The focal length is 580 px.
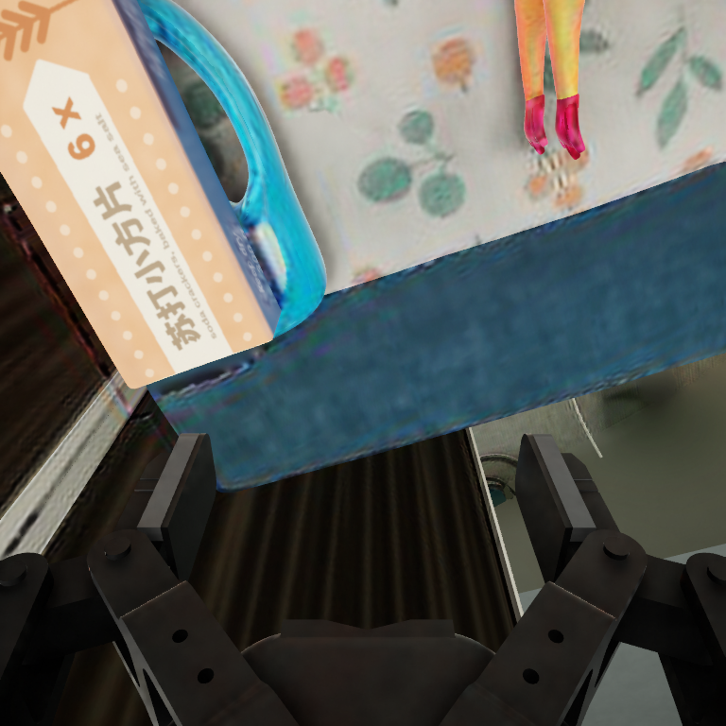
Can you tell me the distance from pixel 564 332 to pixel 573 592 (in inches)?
14.35

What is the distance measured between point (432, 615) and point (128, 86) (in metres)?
0.611

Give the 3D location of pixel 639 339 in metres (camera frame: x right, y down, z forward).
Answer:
(0.214, -0.018, 0.451)

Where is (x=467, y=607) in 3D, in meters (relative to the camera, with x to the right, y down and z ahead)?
(0.127, 0.298, 0.711)

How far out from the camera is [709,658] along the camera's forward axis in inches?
4.55

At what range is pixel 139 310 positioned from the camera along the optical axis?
33.3 cm

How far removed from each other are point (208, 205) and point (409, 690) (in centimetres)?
26.7

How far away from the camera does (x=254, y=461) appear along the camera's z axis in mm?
508

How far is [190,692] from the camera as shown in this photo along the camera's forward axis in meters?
0.087

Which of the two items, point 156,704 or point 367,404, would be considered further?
point 367,404

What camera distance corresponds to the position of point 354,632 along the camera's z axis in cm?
10.4

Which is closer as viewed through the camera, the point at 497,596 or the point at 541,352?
the point at 541,352

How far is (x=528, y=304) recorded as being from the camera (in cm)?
43.7

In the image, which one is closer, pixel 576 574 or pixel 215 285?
pixel 576 574

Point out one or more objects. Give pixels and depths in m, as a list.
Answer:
- rubber chicken (559, 30): 0.287 m
- blue pump bottle (273, 227): 0.349 m

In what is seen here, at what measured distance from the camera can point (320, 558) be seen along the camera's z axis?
2.203 feet

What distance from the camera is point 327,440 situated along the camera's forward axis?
497 millimetres

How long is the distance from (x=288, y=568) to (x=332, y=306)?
13.24 inches
